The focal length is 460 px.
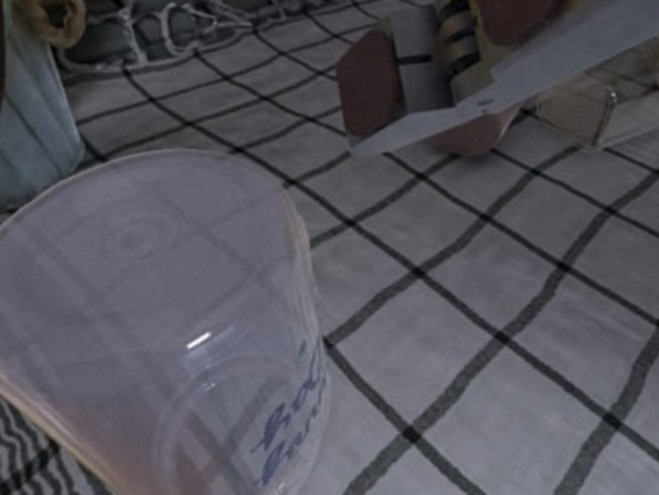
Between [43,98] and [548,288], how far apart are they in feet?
1.010

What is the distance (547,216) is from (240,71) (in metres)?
0.293

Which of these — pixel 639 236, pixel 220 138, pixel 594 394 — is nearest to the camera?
pixel 594 394

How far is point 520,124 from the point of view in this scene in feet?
1.099

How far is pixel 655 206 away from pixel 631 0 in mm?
246

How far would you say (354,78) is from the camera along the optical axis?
0.150m

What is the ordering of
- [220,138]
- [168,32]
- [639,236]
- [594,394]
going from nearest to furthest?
1. [594,394]
2. [639,236]
3. [220,138]
4. [168,32]

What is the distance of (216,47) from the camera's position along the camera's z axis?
1.461ft

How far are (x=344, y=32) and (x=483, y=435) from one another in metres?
0.405

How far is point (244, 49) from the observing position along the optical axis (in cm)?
44.3

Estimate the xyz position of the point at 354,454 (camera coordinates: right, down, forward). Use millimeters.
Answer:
(12, 79, 194)

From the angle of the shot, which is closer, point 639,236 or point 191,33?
point 639,236

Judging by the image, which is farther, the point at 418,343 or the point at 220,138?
the point at 220,138

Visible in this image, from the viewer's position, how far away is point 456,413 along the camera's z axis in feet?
0.659

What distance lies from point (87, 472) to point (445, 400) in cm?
14.0

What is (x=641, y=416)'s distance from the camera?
0.190m

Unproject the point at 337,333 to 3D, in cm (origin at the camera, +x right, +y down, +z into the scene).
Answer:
(0.6, 3.9, 22.9)

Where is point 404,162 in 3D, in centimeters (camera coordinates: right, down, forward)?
(5.3, -6.0, 31.3)

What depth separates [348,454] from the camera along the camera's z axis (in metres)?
0.194

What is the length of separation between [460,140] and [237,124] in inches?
6.62

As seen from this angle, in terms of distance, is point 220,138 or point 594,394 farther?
point 220,138

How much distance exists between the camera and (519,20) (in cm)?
8.8

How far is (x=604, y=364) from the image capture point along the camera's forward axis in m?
0.205
